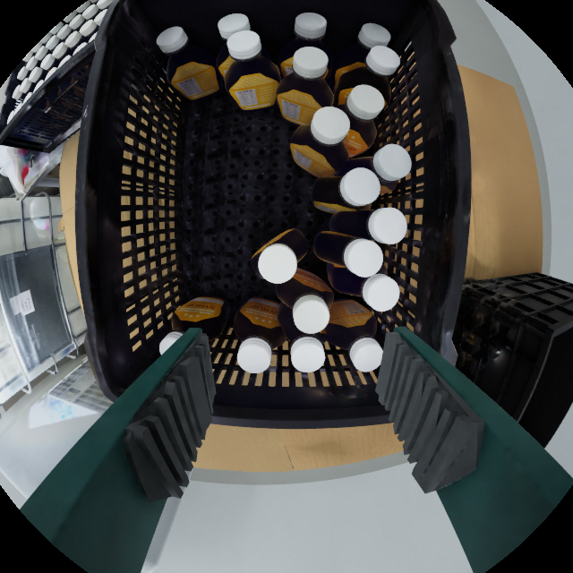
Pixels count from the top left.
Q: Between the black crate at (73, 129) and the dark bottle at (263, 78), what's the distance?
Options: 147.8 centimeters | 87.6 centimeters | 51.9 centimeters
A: 51.9 centimeters
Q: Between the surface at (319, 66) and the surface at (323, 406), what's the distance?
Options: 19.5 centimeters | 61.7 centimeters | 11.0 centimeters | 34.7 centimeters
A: 34.7 centimeters
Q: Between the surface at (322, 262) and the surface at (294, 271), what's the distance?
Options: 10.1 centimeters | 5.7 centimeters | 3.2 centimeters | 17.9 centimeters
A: 17.9 centimeters
